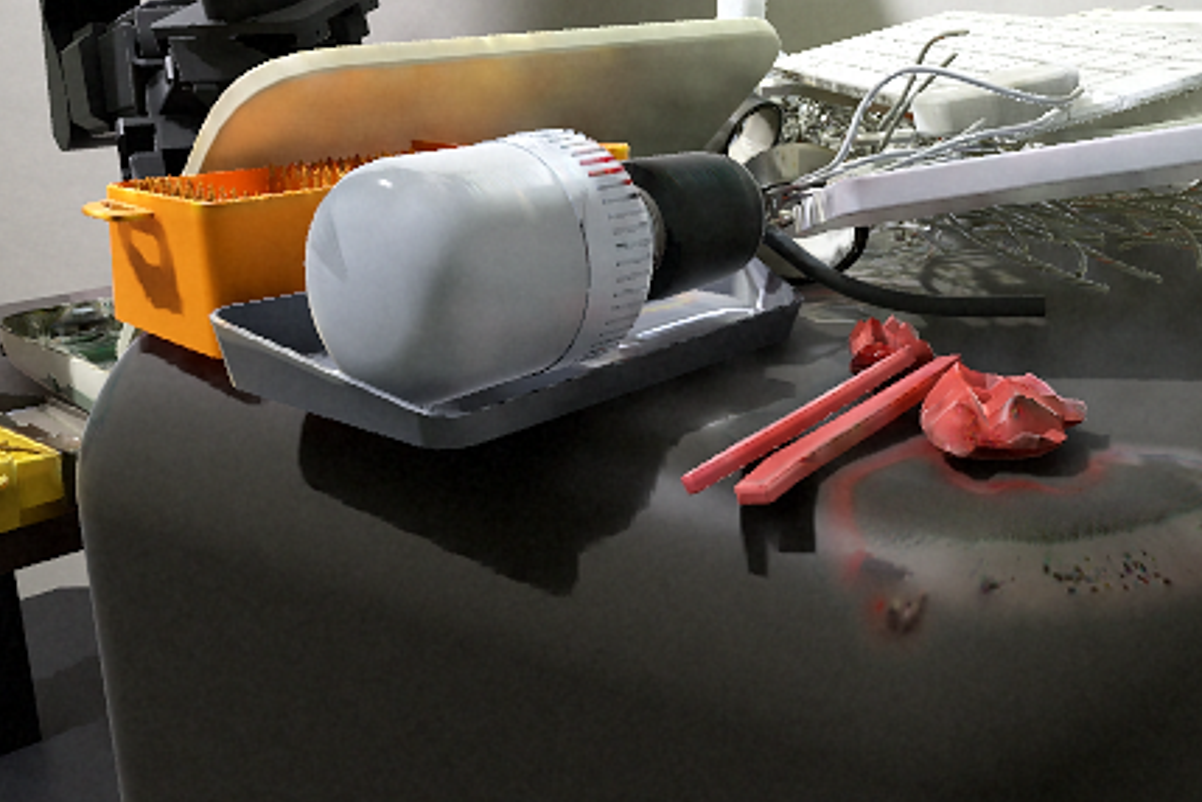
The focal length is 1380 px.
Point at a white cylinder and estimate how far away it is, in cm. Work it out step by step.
Position in the image: (525, 279)
Edge pixels: (514, 134), (557, 369)
Size in the image = sqrt((557 - 514)^2 + (369 - 134)^2) = 239 px
Physical size: about 5.7 cm
Distance from the camera = focal length * physical size / size in the image = 1380 * 5.7 / 239 = 32.9 cm
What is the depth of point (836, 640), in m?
0.260
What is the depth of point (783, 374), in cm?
35.4
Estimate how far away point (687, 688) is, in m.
0.283
